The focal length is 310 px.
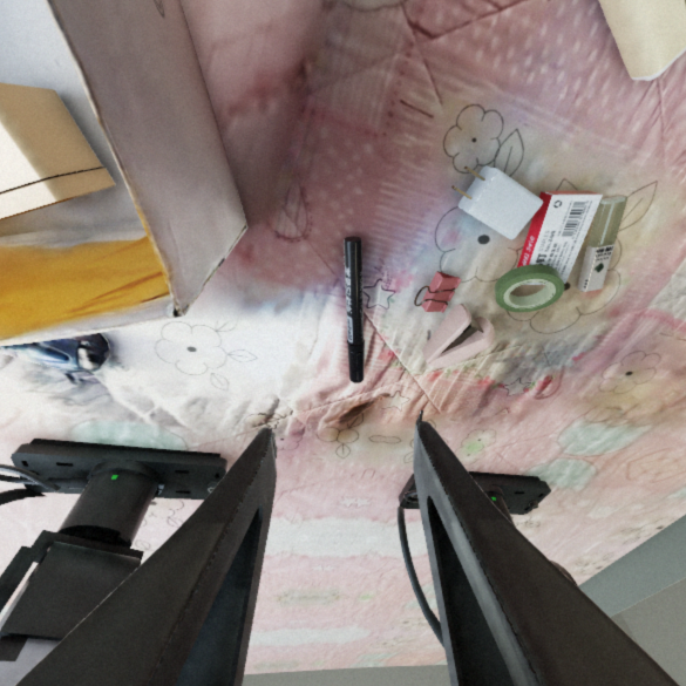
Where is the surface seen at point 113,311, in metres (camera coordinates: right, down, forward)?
(-0.090, -0.016, 0.125)

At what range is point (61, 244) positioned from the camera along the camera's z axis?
177mm

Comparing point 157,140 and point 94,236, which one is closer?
point 157,140

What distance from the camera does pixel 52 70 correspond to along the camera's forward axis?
153mm

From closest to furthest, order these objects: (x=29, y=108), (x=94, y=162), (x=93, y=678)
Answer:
(x=93, y=678), (x=29, y=108), (x=94, y=162)

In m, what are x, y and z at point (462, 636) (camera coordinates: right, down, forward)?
(0.027, 0.063, 0.077)

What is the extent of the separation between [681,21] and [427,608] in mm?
490

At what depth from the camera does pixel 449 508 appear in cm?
6.9

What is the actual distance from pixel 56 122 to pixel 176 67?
0.083m

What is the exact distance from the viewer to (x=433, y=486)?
0.080 meters

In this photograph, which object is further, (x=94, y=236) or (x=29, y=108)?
(x=94, y=236)

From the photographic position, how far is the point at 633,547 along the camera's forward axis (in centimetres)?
61.8

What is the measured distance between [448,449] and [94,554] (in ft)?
1.074

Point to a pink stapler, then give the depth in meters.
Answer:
(460, 343), 0.263 meters

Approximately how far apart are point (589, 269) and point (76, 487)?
20.29 inches

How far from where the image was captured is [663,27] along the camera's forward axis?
13.3 centimetres

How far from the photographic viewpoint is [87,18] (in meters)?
0.071

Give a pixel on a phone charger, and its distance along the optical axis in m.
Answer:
[487,201], 0.188 m

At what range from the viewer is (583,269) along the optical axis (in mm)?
242

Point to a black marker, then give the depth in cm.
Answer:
(353, 277), 22.6 cm
